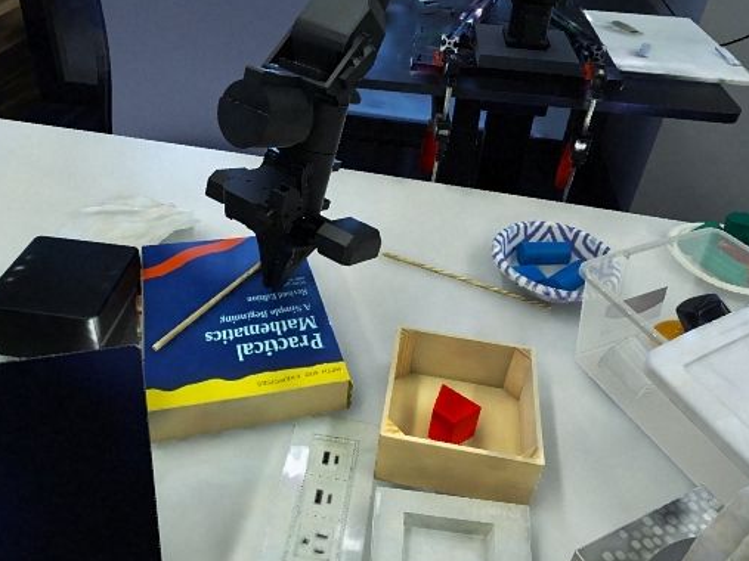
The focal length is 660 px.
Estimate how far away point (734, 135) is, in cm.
189.9
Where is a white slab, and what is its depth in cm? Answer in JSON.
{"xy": [698, 52], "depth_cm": 105.0}
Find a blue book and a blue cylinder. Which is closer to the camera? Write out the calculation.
Blue book: pixel (281, 353), depth ≈ 62.1 cm
Blue cylinder: pixel (534, 248), depth ≈ 80.4 cm
Comparison: 62.1 < 80.4
Closer to the camera: blue book
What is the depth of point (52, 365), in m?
0.42
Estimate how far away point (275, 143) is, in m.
0.56
